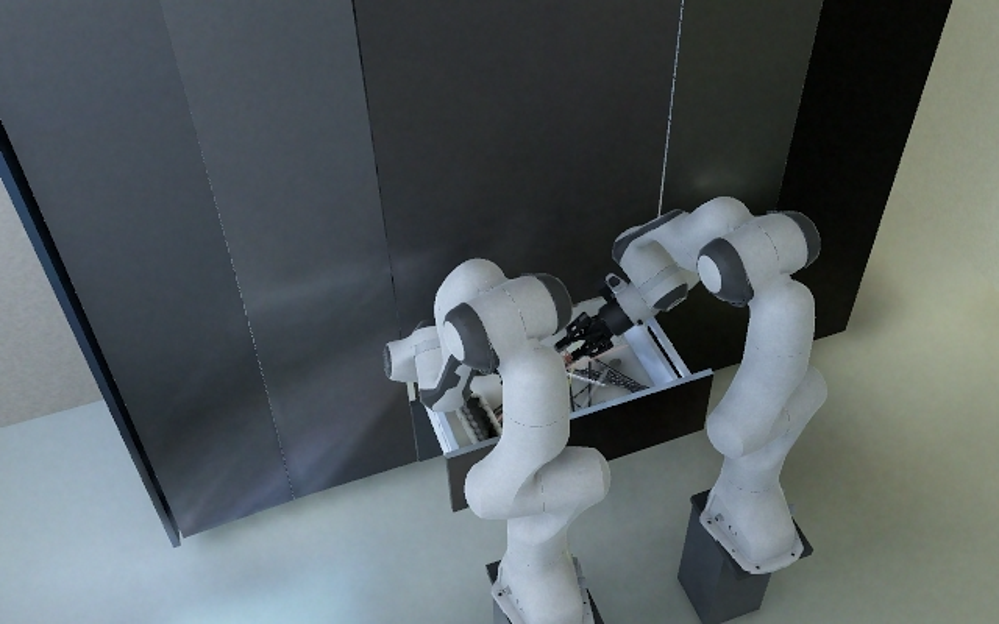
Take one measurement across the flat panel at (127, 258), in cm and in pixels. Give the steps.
Actual span: about 28.1 cm
Edge pixels: (68, 275), (224, 232)
Apparent span = sqrt((224 - 68)^2 + (275 - 232)^2) = 162 px
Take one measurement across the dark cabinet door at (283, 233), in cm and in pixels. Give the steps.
Actual span: about 29.4 cm
Edge pixels: (228, 249), (380, 208)
Apparent span = sqrt((380 - 228)^2 + (249 - 208)^2) = 157 px
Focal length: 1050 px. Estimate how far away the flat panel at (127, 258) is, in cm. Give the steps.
Depth = focal length * actual span / apparent span = 1050 * 28.1 / 162 = 182.1 cm
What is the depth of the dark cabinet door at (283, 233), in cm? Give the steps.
Depth = focal length * actual span / apparent span = 1050 * 29.4 / 157 = 196.6 cm
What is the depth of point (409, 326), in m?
2.274
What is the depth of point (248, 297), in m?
2.054
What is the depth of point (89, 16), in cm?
156.4
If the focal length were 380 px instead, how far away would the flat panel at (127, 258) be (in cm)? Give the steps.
Depth = focal length * actual span / apparent span = 380 * 28.1 / 162 = 65.9 cm
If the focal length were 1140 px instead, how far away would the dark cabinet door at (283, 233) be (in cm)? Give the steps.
Depth = focal length * actual span / apparent span = 1140 * 29.4 / 157 = 213.5 cm
